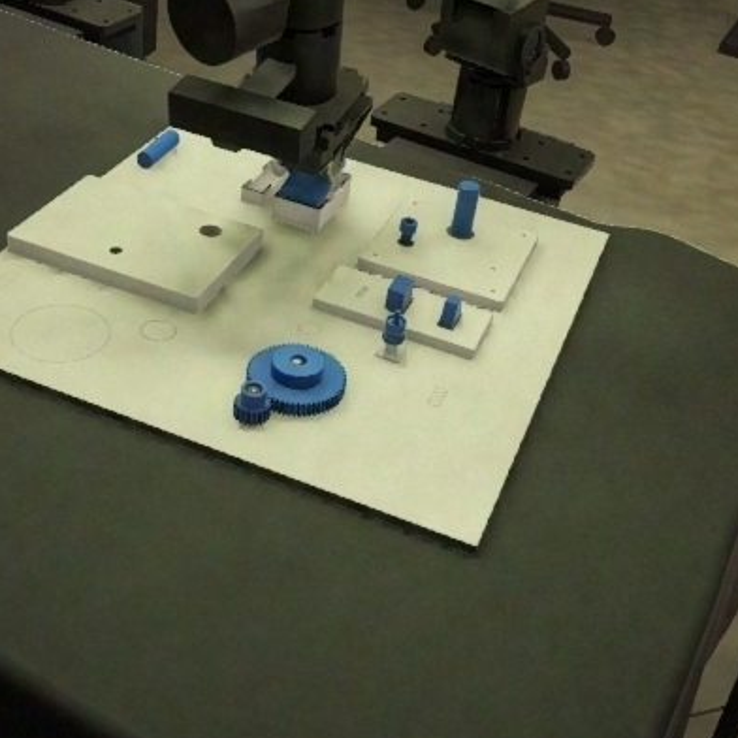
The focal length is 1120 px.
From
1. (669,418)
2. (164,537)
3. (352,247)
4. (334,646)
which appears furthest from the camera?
(352,247)

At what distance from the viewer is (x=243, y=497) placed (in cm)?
62.7

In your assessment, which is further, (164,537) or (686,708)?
(686,708)

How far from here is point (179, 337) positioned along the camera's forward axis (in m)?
0.724

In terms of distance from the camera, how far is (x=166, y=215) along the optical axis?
817mm

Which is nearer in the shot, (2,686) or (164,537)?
(2,686)

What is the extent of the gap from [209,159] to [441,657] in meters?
0.511

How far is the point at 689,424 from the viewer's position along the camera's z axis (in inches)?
28.71

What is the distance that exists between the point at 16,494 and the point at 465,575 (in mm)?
247

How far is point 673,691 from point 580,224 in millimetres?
461

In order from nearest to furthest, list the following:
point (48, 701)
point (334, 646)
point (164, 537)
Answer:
1. point (48, 701)
2. point (334, 646)
3. point (164, 537)

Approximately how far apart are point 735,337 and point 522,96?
0.300 m

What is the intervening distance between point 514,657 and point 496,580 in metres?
0.050

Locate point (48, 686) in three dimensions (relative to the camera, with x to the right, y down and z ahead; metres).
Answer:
(-0.147, 0.145, 0.514)

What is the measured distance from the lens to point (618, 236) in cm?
91.6

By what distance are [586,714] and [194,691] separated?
0.184m

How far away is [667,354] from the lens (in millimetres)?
793

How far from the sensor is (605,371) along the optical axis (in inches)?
30.19

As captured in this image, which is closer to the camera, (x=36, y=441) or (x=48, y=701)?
(x=48, y=701)

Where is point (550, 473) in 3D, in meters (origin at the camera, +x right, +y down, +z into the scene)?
(0.108, 0.062, 0.677)

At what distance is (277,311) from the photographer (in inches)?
29.99

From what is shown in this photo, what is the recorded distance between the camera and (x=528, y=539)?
0.631m

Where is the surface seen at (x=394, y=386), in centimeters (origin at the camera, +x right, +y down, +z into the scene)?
(1.6, 1.1, 71.3)
